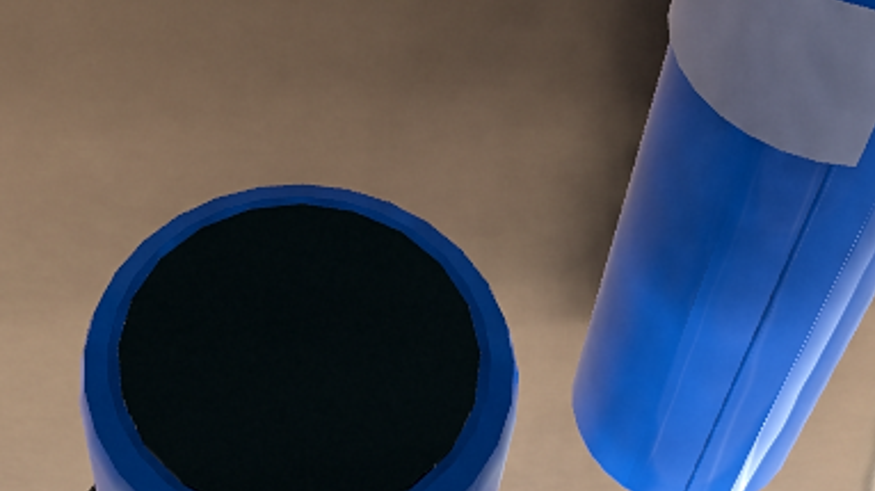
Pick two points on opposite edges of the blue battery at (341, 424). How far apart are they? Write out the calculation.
True span ≈ 2.1 cm
Edges: (82, 424), (513, 424)
Span in pixels = 513 - 82 = 431 px
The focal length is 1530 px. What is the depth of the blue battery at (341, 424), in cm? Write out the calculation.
Distance = focal length × true span / span in pixels = 1530 × 2.1 / 431 = 7.5 cm
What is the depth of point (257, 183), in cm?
14.8
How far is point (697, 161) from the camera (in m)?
0.12
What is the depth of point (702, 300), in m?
0.12
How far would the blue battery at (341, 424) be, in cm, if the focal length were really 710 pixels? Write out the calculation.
Distance = focal length × true span / span in pixels = 710 × 2.1 / 431 = 3.5 cm
